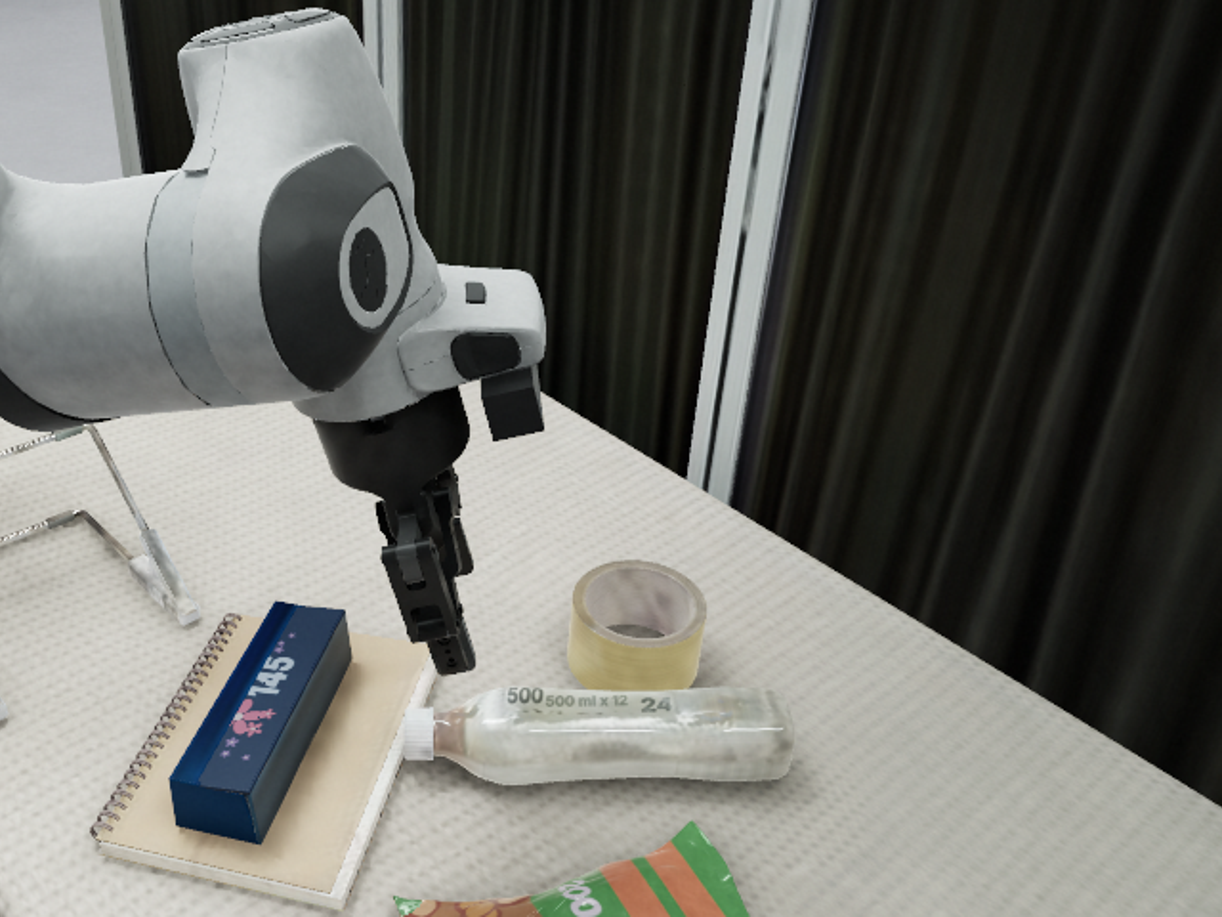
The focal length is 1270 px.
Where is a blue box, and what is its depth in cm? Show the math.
Location: (256, 719)
Edges: (217, 696), (310, 743)
Apparent size = √((310 - 217)² + (743 - 696)²) = 104 px
True size ≈ 6.4 cm
Distance = focal length · true size / apparent size = 1270 · 6.4 / 104 = 78.2 cm
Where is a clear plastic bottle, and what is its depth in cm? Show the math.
Location: (653, 734)
Edges: (433, 735), (793, 735)
Apparent size = 793 - 433 = 360 px
True size ≈ 21.5 cm
Distance = focal length · true size / apparent size = 1270 · 21.5 / 360 = 75.8 cm
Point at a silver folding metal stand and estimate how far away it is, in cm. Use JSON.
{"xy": [157, 575], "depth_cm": 90.6}
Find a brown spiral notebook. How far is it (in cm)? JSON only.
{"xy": [335, 837], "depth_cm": 72.5}
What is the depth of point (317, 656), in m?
0.79
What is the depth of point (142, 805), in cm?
74.0
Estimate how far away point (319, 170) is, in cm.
48.5
